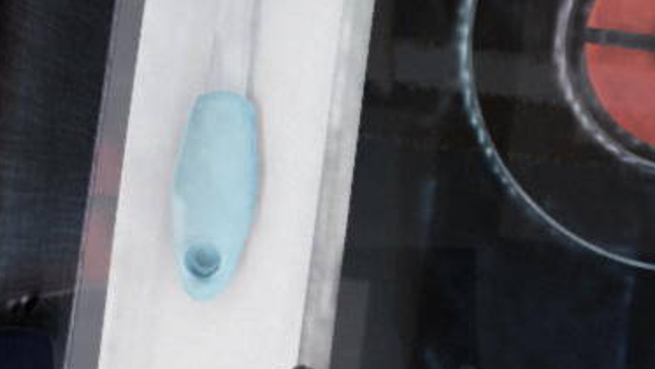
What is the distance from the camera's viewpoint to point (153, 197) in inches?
7.25

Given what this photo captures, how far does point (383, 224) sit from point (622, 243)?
0.189 feet

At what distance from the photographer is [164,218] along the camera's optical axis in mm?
184

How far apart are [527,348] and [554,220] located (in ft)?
0.103

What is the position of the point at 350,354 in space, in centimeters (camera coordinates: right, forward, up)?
(0.6, 17.3, -4.0)

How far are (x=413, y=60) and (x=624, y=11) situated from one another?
0.053m

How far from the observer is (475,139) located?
6.80 inches

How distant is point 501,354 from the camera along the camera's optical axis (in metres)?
0.169

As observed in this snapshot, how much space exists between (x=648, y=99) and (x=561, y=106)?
0.070 ft

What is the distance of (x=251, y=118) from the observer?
0.583 feet

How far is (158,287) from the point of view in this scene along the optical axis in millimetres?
183

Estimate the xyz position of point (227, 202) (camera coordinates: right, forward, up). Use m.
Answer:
(-0.023, 0.175, -0.004)

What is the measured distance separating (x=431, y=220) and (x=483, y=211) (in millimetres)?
13

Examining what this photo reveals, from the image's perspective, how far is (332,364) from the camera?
173mm

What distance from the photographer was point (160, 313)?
182 mm

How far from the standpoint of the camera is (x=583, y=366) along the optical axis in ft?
0.546

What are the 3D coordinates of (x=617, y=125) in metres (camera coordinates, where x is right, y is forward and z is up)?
(0.070, 0.169, 0.014)

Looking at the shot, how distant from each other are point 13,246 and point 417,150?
19.1 cm
